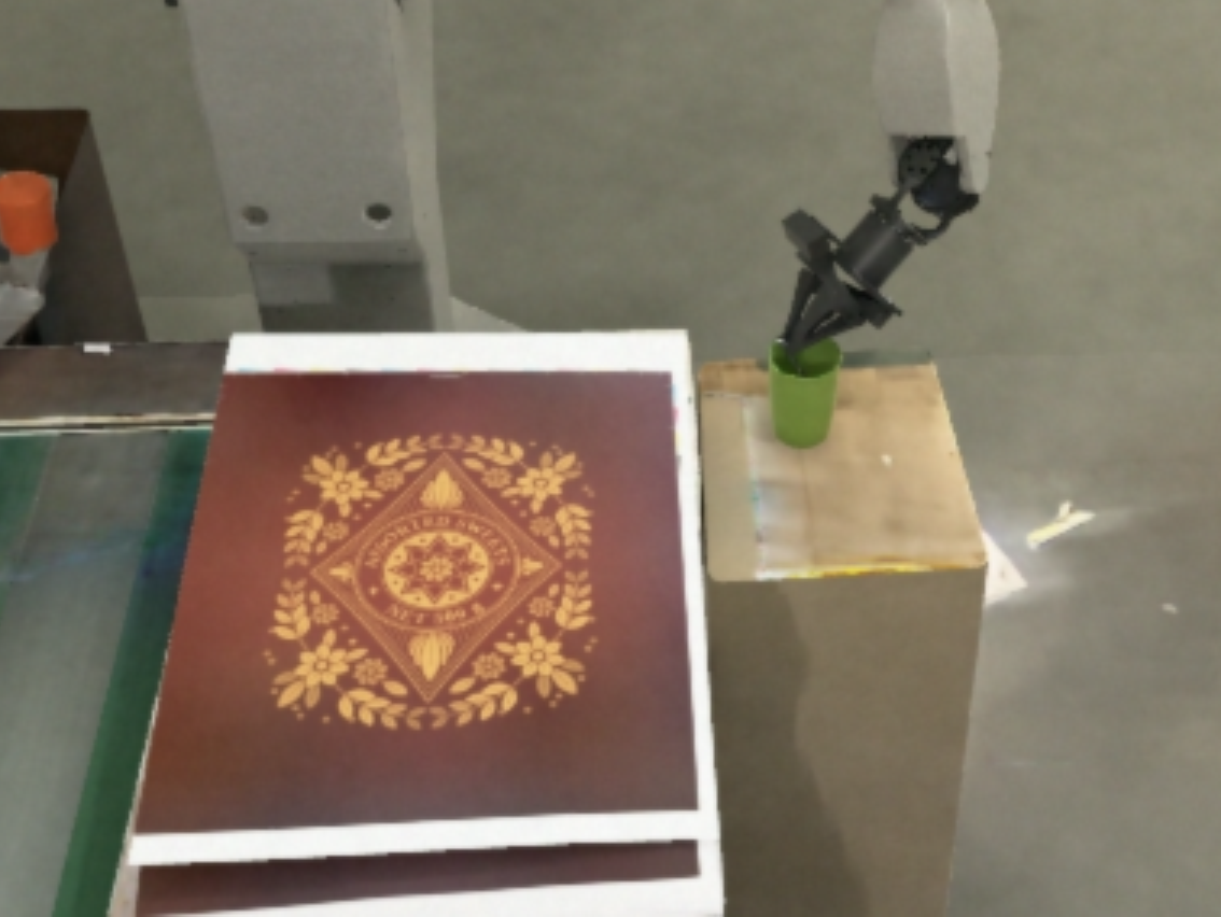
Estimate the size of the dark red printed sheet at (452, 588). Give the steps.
True size ≈ 38.6 cm
Endpoints: (178, 601), (700, 577)
Size in pixels = √((700 − 178)² + (601 − 577)²) = 523 px
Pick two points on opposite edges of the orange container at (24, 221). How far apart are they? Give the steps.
True size ≈ 8.8 cm
Endpoints: (17, 171), (29, 254)
Size in pixels = √((29 − 17)² + (254 − 171)²) = 84 px
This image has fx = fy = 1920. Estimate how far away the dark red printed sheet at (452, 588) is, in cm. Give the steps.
Distance = focal length × true size ÷ size in pixels = 1920 × 38.6 ÷ 523 = 141.7 cm
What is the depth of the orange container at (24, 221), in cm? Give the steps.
Distance = focal length × true size ÷ size in pixels = 1920 × 8.8 ÷ 84 = 201.1 cm
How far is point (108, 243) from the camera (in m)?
2.334
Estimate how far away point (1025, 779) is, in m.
2.563
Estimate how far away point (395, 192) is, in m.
1.882
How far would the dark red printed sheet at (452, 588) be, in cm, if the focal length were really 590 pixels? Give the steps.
Distance = focal length × true size ÷ size in pixels = 590 × 38.6 ÷ 523 = 43.5 cm
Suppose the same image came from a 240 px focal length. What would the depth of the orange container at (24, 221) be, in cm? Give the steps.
Distance = focal length × true size ÷ size in pixels = 240 × 8.8 ÷ 84 = 25.1 cm
